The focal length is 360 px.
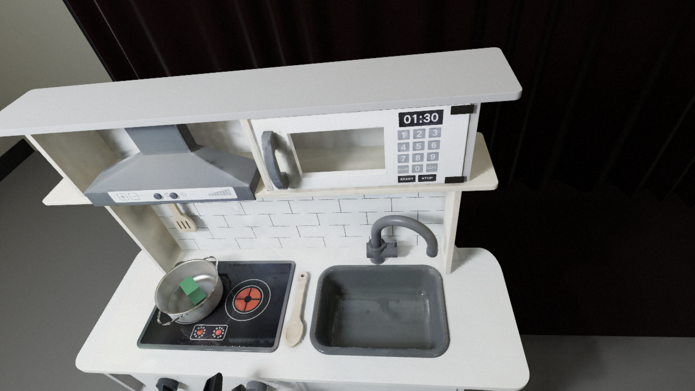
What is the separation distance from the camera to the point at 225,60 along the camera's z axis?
1.25m

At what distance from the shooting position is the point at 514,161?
4.874ft

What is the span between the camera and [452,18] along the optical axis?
115.4cm

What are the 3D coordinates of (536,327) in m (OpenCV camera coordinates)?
(0.601, 0.419, 1.140)

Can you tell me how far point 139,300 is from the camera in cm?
74.3

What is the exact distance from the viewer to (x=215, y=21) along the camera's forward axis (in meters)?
1.17

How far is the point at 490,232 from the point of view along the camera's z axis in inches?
56.16

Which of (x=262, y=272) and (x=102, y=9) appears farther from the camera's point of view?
(x=102, y=9)

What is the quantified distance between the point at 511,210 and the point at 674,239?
54.8 centimetres

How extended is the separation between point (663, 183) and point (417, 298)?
129.7 cm

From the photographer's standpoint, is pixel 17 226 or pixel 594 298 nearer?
pixel 594 298

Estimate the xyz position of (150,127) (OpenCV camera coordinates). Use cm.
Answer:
(-27.9, -9.6, 50.8)

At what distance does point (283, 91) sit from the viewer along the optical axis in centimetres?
46.5

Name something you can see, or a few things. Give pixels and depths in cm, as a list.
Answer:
- pot (170,288): 72.2 cm
- wooden slotted spatula (181,218): 71.5 cm
- green block (197,295): 70.4 cm
- tap spout (411,225): 61.9 cm
- microwave door (367,160): 49.4 cm
- wooden spoon (296,330): 64.6 cm

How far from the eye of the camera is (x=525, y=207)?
58.76 inches

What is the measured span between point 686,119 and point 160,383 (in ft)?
5.75

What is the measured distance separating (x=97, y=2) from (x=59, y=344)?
1200mm

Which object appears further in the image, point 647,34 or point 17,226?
point 17,226
